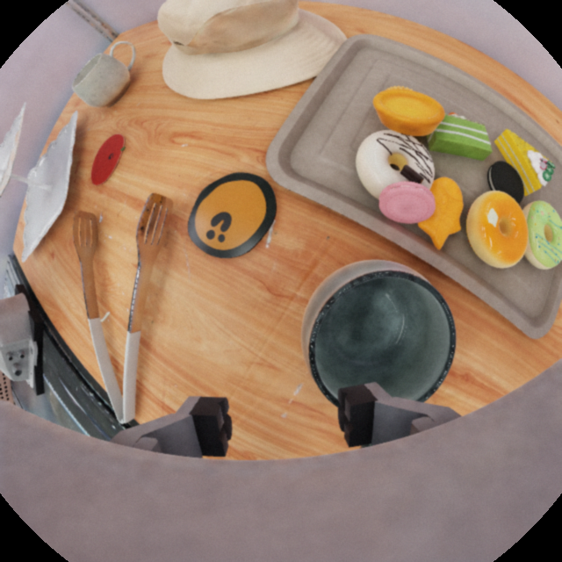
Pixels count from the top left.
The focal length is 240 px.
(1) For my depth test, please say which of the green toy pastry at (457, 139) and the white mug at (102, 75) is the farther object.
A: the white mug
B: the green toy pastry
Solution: A
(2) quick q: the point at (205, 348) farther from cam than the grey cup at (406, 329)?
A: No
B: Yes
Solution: B
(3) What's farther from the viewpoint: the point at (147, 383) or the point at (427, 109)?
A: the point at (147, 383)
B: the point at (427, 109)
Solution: A
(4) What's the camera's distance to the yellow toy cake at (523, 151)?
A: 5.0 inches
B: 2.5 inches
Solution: A
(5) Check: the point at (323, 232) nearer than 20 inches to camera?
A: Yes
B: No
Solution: A
